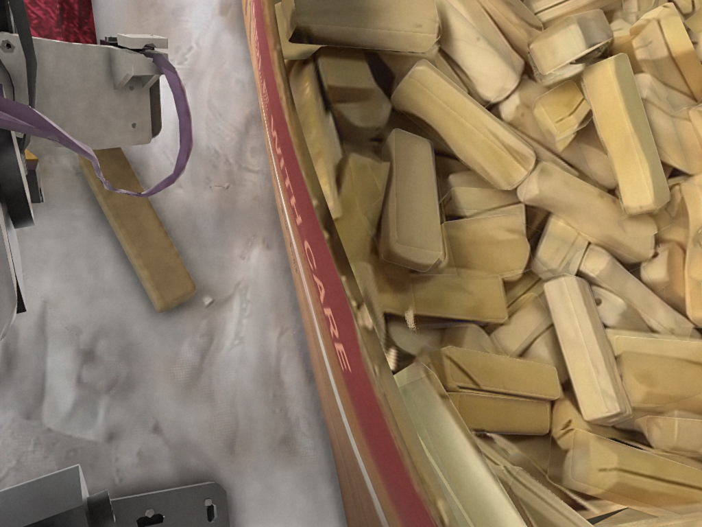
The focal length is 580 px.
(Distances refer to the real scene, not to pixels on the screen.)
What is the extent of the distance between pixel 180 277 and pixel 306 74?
0.532 feet

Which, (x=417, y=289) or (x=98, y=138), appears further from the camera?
(x=417, y=289)

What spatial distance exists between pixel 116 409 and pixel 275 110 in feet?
0.70

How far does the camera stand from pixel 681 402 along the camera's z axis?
15.12 inches

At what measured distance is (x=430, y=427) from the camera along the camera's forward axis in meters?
0.24

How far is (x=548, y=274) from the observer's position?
425 mm

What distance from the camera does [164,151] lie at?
1.370 feet

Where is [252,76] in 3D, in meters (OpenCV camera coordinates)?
(-0.080, -0.151, 0.466)

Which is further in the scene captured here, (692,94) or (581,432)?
(692,94)

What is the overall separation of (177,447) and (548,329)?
26.4cm

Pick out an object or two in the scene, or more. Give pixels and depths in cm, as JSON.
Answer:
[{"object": "brown wooden block", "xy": [130, 213], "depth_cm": 36.9}, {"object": "grayish-beige wooden block", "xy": [415, 202], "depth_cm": 36.3}]

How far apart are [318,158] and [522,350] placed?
0.20 m

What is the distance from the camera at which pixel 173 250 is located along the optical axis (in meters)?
0.37

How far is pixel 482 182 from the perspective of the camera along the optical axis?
43.1 cm

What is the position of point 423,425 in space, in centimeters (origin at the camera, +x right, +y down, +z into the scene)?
(3.0, 6.6, 23.6)

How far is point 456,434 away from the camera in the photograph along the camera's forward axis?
9.35 inches

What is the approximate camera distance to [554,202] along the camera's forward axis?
0.42 metres

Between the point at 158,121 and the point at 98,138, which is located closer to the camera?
the point at 98,138
